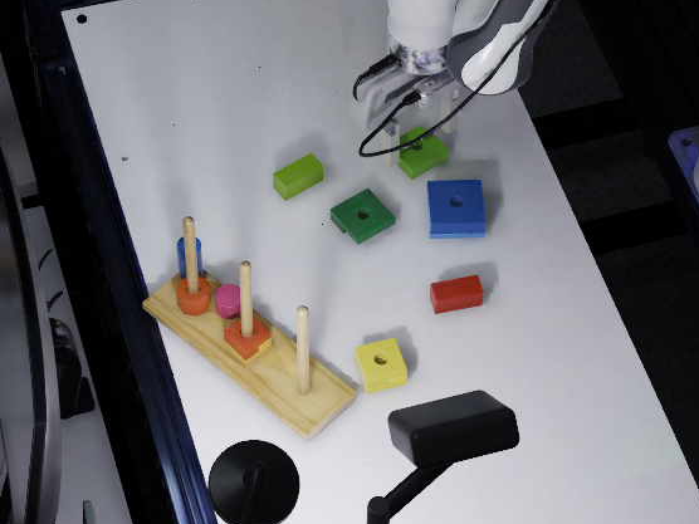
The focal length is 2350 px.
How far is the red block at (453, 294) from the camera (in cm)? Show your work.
True size ~ 6.5 cm
Opposite edges: (430, 299), (482, 289)
Size in the image = sqrt((482 - 430)**2 + (299 - 289)**2) = 53 px
Distance from the camera = focal length * true size / size in the image = 2350 * 6.5 / 53 = 288.2 cm
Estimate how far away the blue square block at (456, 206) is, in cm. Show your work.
True size ~ 6.9 cm
Opposite edges: (429, 206), (484, 206)
Size in the image = 484 - 429 = 55 px
Distance from the camera = focal length * true size / size in the image = 2350 * 6.9 / 55 = 294.8 cm
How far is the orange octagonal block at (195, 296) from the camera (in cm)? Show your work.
True size ~ 4.2 cm
Opposite edges: (176, 296), (210, 296)
Size in the image = 210 - 176 = 34 px
Distance from the camera = focal length * true size / size in the image = 2350 * 4.2 / 34 = 290.3 cm
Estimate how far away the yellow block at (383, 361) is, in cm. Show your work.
True size ~ 5.4 cm
Opposite edges: (359, 369), (402, 355)
Size in the image = sqrt((402 - 359)**2 + (369 - 355)**2) = 45 px
Distance from the camera = focal length * true size / size in the image = 2350 * 5.4 / 45 = 282.0 cm
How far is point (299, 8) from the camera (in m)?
3.19
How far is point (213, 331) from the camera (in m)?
2.83
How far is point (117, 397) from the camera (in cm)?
339.5
